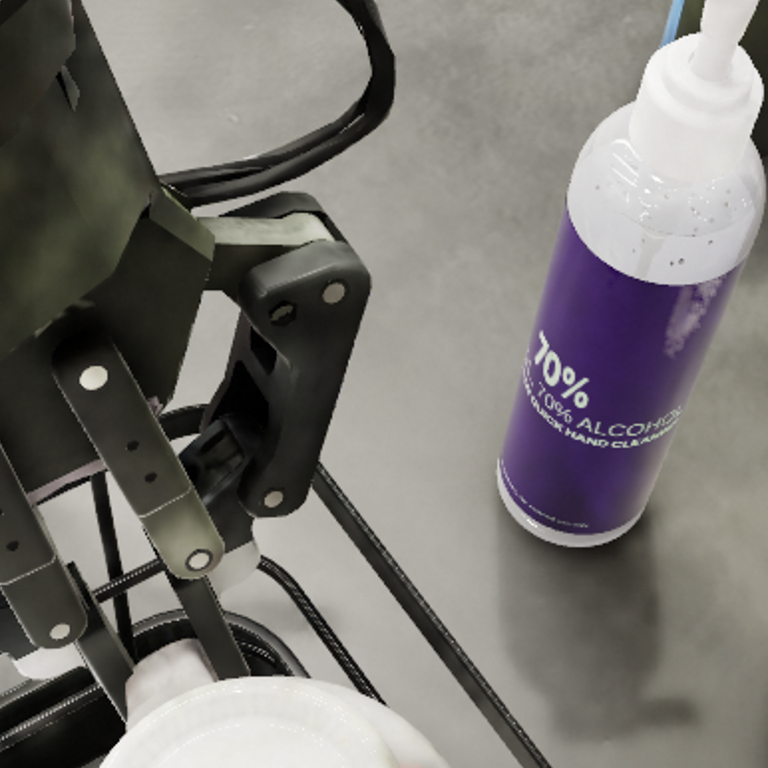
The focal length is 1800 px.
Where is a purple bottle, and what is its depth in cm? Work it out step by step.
Position in the image: (607, 375)
Opposite edges: (567, 190), (741, 270)
Size in the image = sqrt((741 - 567)^2 + (270 - 190)^2) = 192 px
True size ≈ 4.6 cm
Depth = focal length * true size / size in the image = 1800 * 4.6 / 192 = 43.1 cm
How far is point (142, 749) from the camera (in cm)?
32.2
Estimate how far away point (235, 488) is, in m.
0.353
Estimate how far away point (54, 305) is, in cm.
27.6
